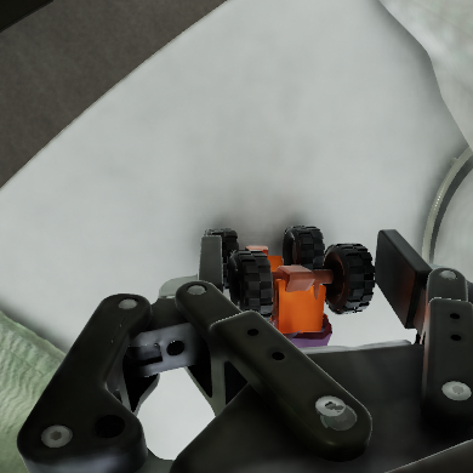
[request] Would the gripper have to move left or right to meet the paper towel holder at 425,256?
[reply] right
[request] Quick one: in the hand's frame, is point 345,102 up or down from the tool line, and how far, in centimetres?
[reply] up by 5.2
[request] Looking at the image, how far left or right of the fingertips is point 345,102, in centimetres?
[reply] right by 3.2
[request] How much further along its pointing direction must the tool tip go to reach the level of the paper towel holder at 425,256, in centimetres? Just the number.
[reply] 5.7
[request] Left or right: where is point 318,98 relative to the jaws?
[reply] right
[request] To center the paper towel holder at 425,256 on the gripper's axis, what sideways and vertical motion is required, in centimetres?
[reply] right by 8.8, then down by 3.1
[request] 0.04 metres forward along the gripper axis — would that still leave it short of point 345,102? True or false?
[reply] True
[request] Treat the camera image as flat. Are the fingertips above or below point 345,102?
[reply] Below
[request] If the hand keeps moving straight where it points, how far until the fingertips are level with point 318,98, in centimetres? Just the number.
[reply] 5.5
